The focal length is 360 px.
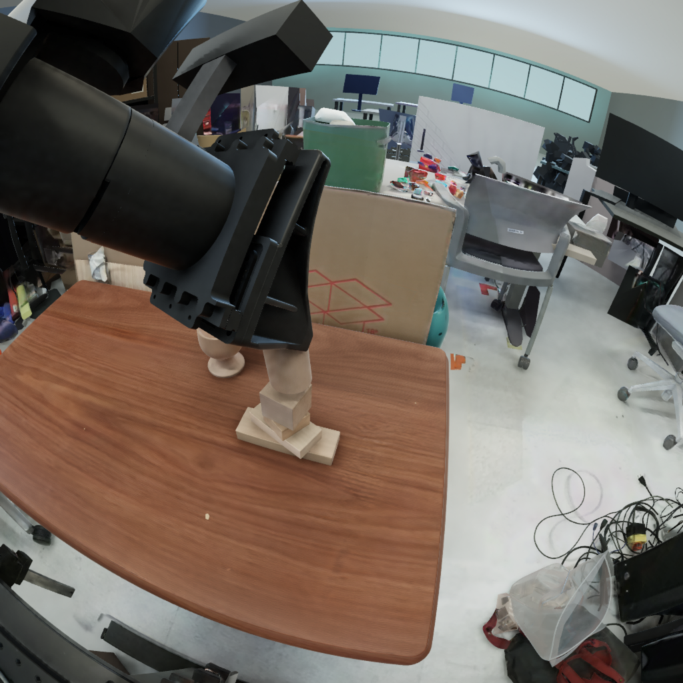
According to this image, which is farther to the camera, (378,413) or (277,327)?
(378,413)

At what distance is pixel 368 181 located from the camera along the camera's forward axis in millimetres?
1366

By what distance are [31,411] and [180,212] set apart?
0.36 metres

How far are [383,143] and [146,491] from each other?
4.519 ft

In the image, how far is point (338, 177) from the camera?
134.1 cm

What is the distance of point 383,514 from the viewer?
266 millimetres

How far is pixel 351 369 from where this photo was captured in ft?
1.27

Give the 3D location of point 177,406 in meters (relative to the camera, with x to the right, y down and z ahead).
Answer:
(-0.165, 0.066, 0.328)

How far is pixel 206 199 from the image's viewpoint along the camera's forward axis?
5.01 inches

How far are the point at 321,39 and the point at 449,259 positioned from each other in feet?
4.30

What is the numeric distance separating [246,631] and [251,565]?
0.175 ft

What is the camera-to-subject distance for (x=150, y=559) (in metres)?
0.21

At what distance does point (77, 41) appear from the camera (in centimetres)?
6.6

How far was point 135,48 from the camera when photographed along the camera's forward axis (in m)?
0.08

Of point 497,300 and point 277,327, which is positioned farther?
point 497,300

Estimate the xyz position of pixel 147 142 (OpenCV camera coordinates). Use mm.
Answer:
(-70, -72, 101)

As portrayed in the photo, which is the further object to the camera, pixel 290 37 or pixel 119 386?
pixel 119 386
